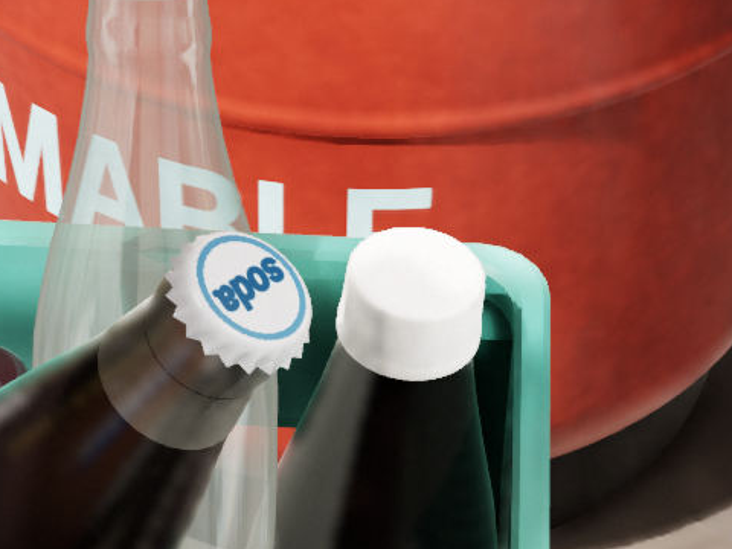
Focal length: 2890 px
**Question:** What distance separates pixel (504, 211) from the camera? (Unit: inches)
**Answer:** about 30.7 in

**Question:** What's the spatial distance between pixel (504, 211) and pixel (403, 46)? (Unit: inches)
**Answer:** about 2.7 in

**Question:** Give me the depth of pixel (705, 205). (Unit: inches)
**Answer:** about 32.3 in

**Question:** If I drew a straight line from pixel (531, 142) to pixel (705, 205), how long would it be? (Unit: inches)
**Answer:** about 3.1 in

**Question:** Give me the direct distance from pixel (32, 465) to pixel (255, 101). (Unit: inches)
**Answer:** about 8.1 in

